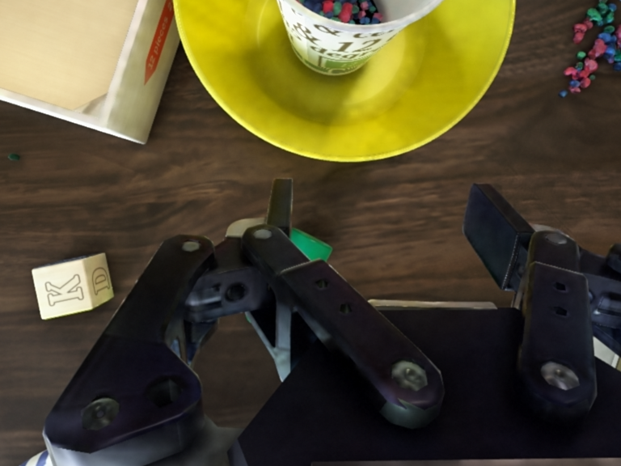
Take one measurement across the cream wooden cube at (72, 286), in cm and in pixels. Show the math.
Physical size ≈ 3.0 cm
Opposite edges: (67, 259), (78, 312)
Apparent size = √((78 − 67)² + (312 − 259)²) = 54 px
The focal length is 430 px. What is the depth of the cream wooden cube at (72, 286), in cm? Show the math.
Distance from the camera = focal length × physical size / apparent size = 430 × 3.0 / 54 = 23.9 cm
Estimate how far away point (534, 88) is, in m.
0.290
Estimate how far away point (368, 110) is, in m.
0.277
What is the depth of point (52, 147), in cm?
27.4
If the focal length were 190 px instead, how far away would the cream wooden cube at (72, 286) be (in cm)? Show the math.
Distance from the camera = focal length × physical size / apparent size = 190 × 3.0 / 54 = 10.6 cm
